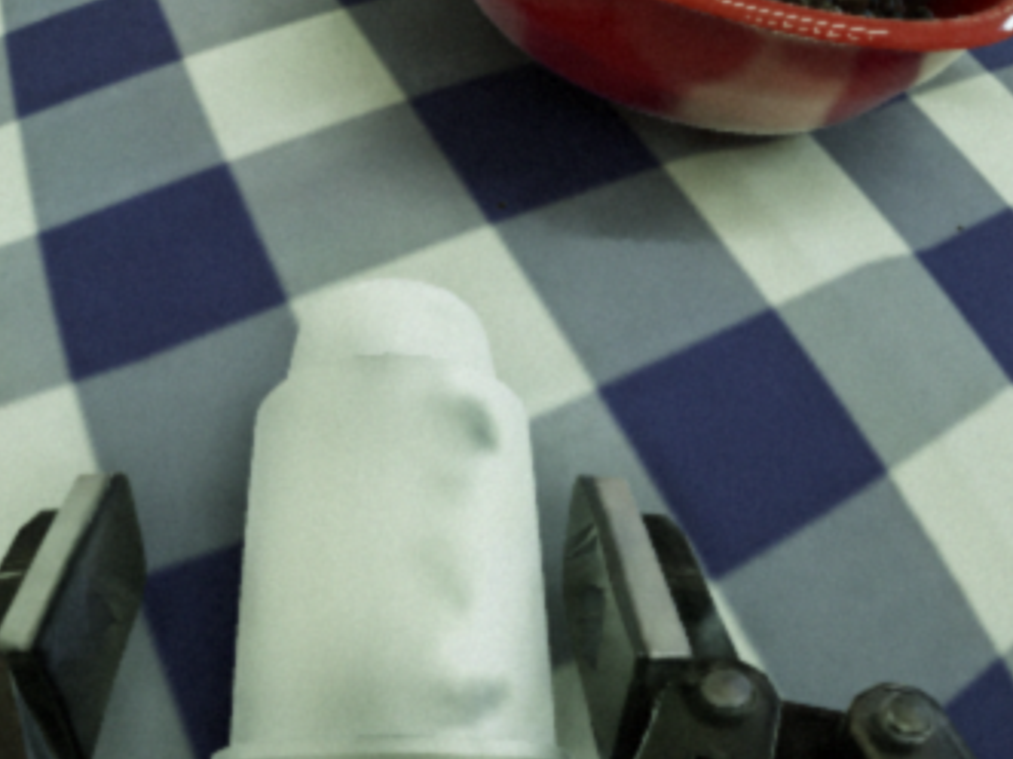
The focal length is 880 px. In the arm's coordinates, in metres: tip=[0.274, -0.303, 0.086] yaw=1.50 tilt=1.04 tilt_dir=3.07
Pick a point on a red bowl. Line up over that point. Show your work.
Red bowl: at (668, 26)
Spot straight below the gripper: (357, 525)
Gap right in the picture ≈ 0.054 m
Gap up in the picture ≈ 0.075 m
Picture right, in the arm's axes = (cos(yaw), sin(yaw)) = (cos(1.50), sin(1.50)) = (0.071, 0.997)
Picture up, in the arm's axes = (-sin(yaw), cos(yaw)) = (-0.997, 0.071)
Move = gap right × picture right + gap up × picture up = 0.054 × (0.071, 0.997) + 0.075 × (-0.997, 0.071) = (-0.071, 0.059) m
Goal = tip + move = (0.274, -0.303) + (-0.071, 0.059) = (0.203, -0.244) m
Length of the move = √((-0.071)² + 0.059²) = 0.092 m
Lined up before the move (within 0.02 m)? 0.092 ≥ 0.02, so no
